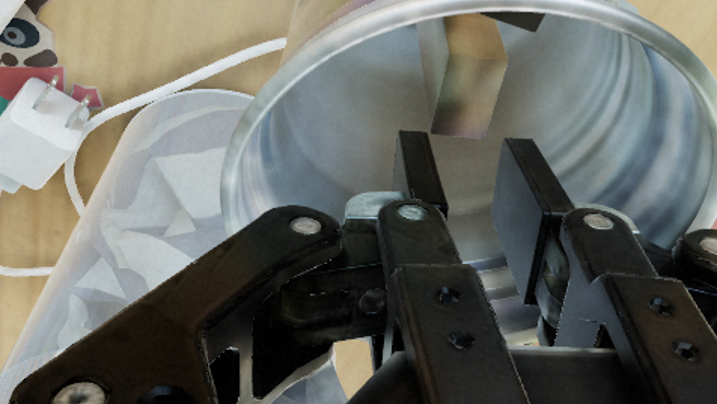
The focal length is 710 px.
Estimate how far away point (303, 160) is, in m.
0.18
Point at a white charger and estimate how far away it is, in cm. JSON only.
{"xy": [47, 122], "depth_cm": 25.9}
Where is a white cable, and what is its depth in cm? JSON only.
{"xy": [216, 70], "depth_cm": 25.3}
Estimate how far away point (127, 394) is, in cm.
8.1
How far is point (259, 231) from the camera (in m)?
0.12
